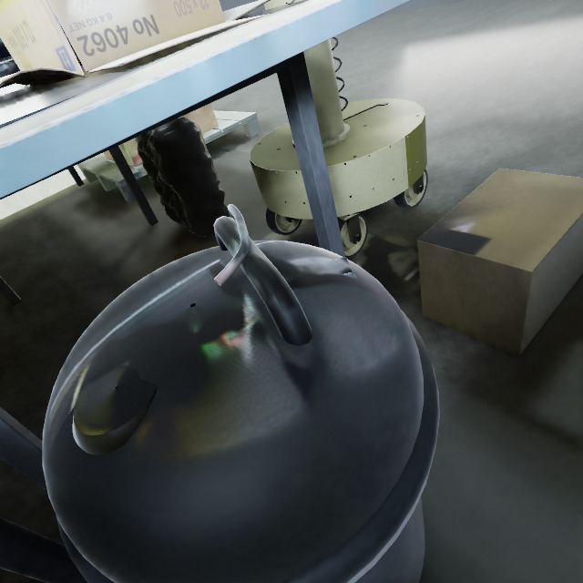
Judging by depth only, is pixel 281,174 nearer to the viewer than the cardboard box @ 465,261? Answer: Nope.
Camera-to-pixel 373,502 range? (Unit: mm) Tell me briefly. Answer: The camera is 280 mm from pixel 373,502.
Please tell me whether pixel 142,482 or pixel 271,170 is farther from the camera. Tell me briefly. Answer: It would be pixel 271,170.
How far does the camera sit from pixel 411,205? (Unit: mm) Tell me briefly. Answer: The depth is 1431 mm.
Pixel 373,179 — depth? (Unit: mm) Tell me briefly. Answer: Around 1126 mm.
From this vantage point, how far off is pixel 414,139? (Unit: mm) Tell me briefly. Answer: Maybe 1152 mm.
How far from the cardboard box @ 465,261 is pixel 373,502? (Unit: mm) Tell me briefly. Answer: About 680 mm apart.
